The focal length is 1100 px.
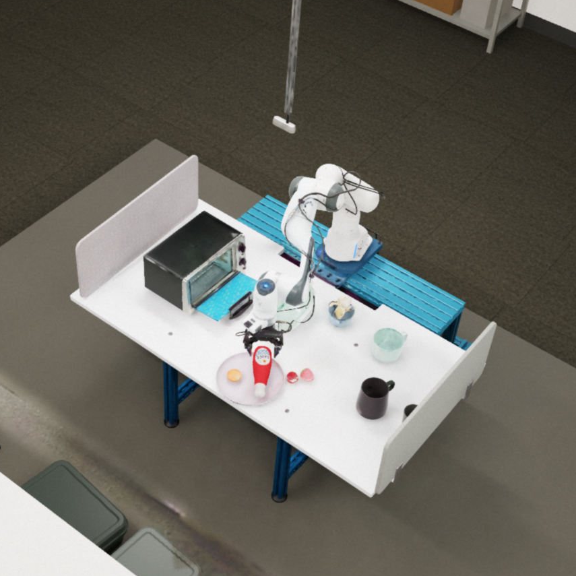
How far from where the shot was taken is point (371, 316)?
460.0 cm

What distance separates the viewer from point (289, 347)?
4.45 m

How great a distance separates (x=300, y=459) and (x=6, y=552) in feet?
4.64

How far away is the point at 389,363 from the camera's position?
4.43 m

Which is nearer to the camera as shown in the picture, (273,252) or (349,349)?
(349,349)

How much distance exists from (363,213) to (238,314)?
161.1 centimetres

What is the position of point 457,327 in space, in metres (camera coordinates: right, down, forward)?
(0.732, 0.169, 4.790)

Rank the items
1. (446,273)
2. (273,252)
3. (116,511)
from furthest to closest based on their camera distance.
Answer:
(446,273), (273,252), (116,511)

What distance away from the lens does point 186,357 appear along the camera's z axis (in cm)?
438.0

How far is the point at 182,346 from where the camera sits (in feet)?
14.49

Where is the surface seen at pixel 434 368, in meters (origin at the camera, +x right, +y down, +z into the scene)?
(0.584, 0.323, 4.422)

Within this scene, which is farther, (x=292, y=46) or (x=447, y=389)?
(x=447, y=389)

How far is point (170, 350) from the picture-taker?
4.40 meters

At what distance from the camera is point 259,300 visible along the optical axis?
3.97 metres

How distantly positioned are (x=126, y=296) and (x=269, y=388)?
0.76 metres

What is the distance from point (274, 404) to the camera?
4.24 metres

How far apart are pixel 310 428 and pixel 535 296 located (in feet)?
6.19
